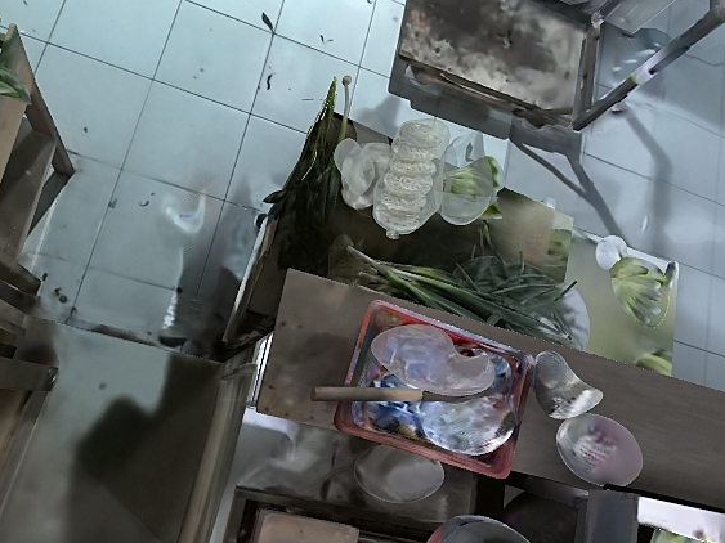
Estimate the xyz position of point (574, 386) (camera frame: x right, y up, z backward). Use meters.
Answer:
(0.434, -0.236, -1.181)

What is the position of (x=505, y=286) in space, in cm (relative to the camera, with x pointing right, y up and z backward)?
(34.7, -3.7, -140.4)

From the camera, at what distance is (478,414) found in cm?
111.6

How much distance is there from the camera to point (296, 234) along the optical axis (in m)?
1.368

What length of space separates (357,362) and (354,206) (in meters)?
0.448

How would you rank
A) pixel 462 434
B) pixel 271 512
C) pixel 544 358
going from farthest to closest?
pixel 544 358 → pixel 462 434 → pixel 271 512

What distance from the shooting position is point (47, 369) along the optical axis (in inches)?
69.91

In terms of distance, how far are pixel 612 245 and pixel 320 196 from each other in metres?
1.061

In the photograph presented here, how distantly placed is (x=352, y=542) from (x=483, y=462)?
1.002 ft

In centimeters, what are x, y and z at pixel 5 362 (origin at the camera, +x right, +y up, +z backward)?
(-92.8, -23.7, -147.3)

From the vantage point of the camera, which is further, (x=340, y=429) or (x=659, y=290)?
(x=659, y=290)

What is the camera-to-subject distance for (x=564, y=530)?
49.17 inches

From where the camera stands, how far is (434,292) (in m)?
1.348

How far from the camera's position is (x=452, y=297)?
1.316 meters

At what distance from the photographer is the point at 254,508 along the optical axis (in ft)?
3.786

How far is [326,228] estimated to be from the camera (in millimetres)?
1385

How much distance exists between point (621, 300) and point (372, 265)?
93.9 centimetres

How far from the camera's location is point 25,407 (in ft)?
5.642

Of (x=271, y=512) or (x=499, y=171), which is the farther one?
(x=499, y=171)

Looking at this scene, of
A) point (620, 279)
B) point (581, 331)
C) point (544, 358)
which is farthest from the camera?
point (620, 279)

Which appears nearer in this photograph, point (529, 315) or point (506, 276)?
point (529, 315)

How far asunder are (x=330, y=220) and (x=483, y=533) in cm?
76.4

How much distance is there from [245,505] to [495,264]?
0.810 meters
